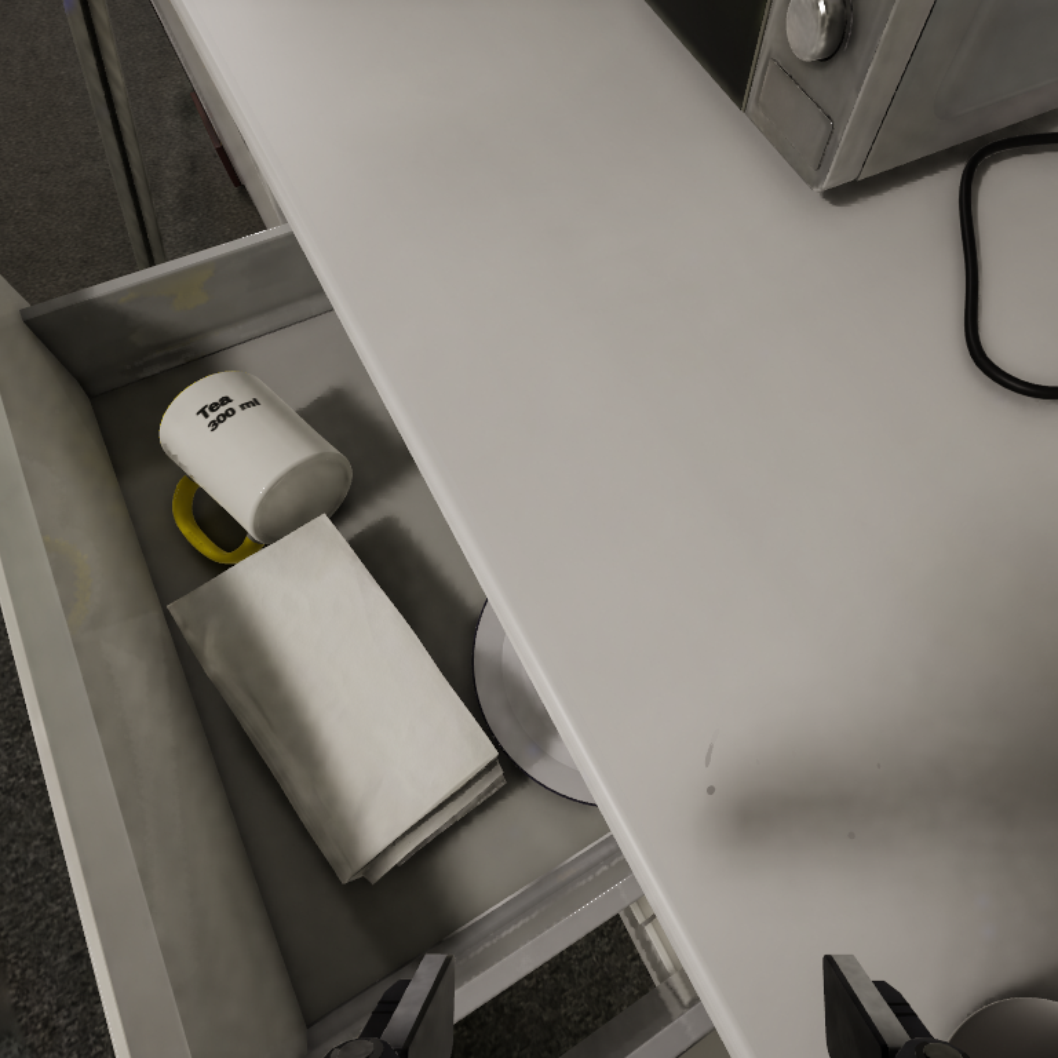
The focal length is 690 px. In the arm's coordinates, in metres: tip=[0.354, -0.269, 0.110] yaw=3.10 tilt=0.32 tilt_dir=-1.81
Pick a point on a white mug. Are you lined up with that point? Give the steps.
White mug: pixel (243, 453)
Where the gripper would land: (601, 903)
Gap right in the image ≈ -0.231 m
Gap up in the image ≈ 0.257 m
Image right, in the arm's axes = (cos(yaw), sin(yaw)) = (cos(3.10), sin(3.10)) = (-0.999, 0.042)
Image up, in the arm's axes = (-sin(yaw), cos(yaw)) = (-0.042, -0.999)
Move = gap right × image right + gap up × image up = -0.231 × (-0.999, 0.042) + 0.257 × (-0.042, -0.999) = (0.220, -0.266) m
Target = tip + move = (0.354, -0.269) + (0.220, -0.266) = (0.574, -0.535) m
Length of the move = √(0.220² + (-0.266)²) = 0.345 m
Lined up (within 0.02 m)? 0.345 ≥ 0.02, so no
